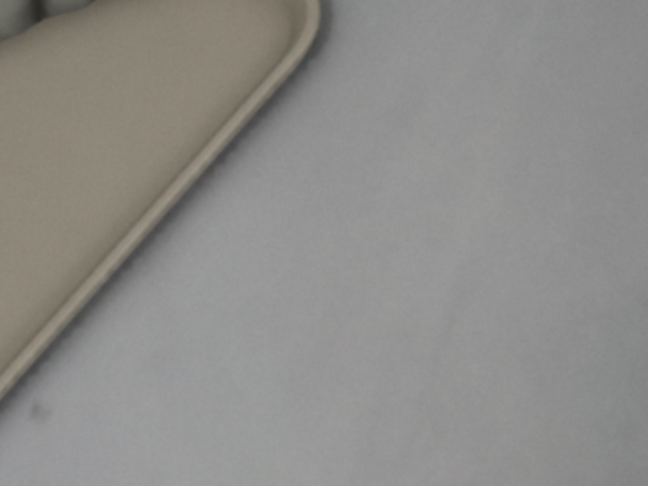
Q1. Report the depth value at the spot at (85, 383).
1: 424 millimeters
2: 247 millimeters
A1. 1: 424 millimeters

Q2. How far does the spot at (571, 347) lie from the point of view of this shot?
1: 393 millimeters
2: 230 millimeters
A2. 1: 393 millimeters

Q3. Who's closer to the camera, the spot at (409, 89) or the spot at (478, 464)?
1: the spot at (409, 89)
2: the spot at (478, 464)
A3. 2: the spot at (478, 464)

Q4. please estimate depth for the spot at (6, 69)
1: 72 millimeters
2: 497 millimeters
3: 137 millimeters
4: 261 millimeters
A4. 2: 497 millimeters

Q5. Camera distance of the spot at (168, 264)?
1: 55 millimeters
2: 110 millimeters
3: 440 millimeters
4: 220 millimeters
A5. 3: 440 millimeters

